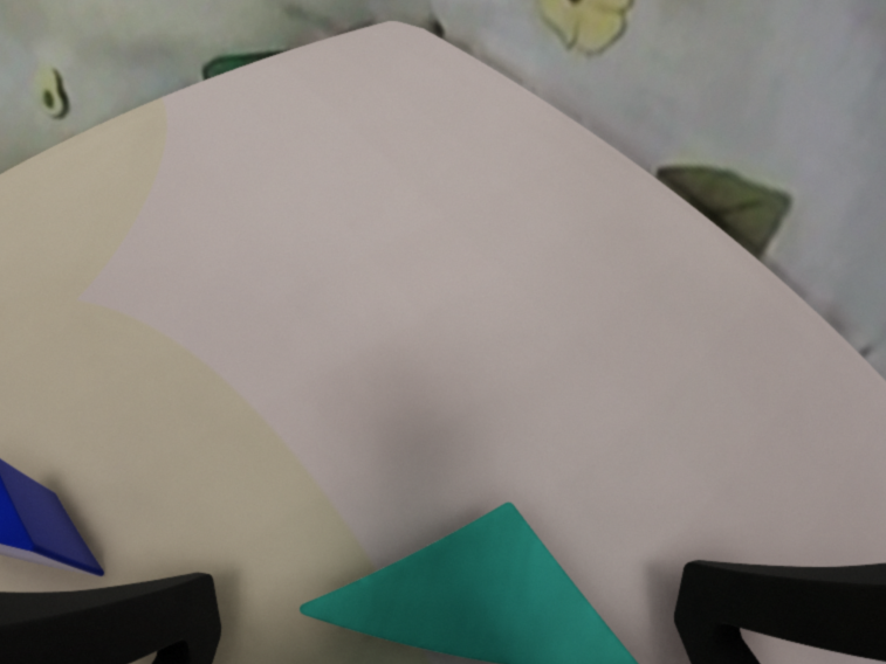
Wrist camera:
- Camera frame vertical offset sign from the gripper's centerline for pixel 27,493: up
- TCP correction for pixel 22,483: left: 9.5 cm, up: 1.3 cm
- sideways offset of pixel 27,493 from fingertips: left: 9.2 cm
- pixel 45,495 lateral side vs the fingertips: left
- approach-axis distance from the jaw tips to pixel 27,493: 0.7 cm
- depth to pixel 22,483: 8.5 cm
